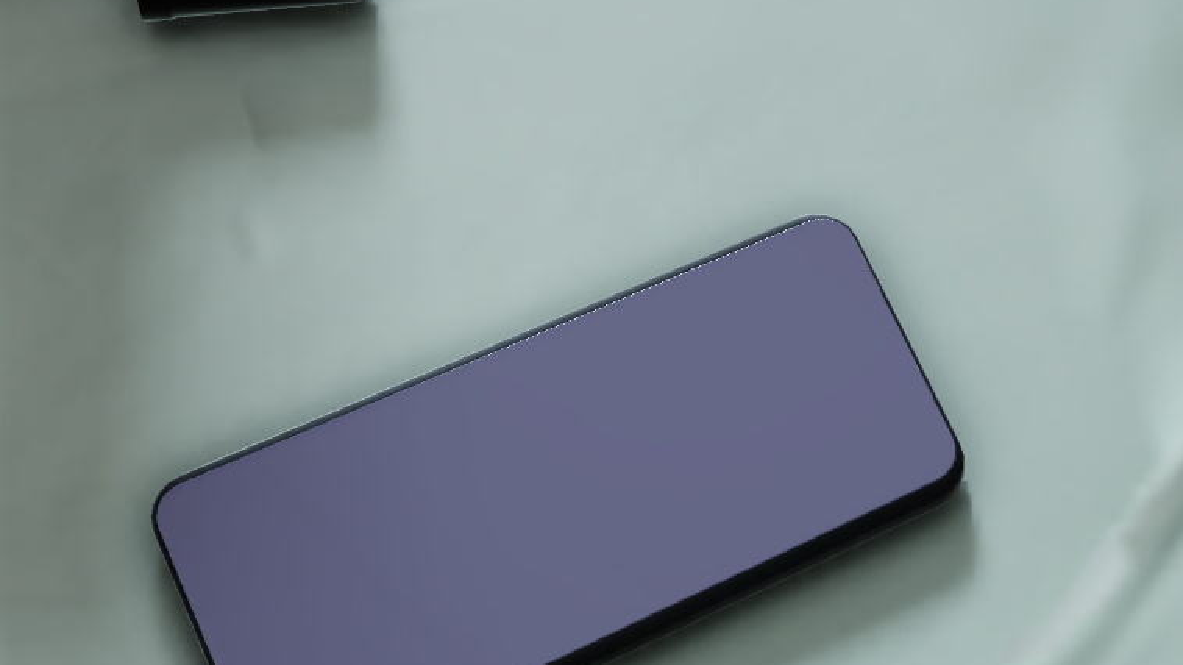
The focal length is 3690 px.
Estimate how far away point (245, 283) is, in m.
0.736
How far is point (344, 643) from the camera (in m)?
0.693
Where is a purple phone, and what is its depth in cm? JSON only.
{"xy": [531, 533], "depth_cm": 70.2}
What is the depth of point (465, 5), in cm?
76.3
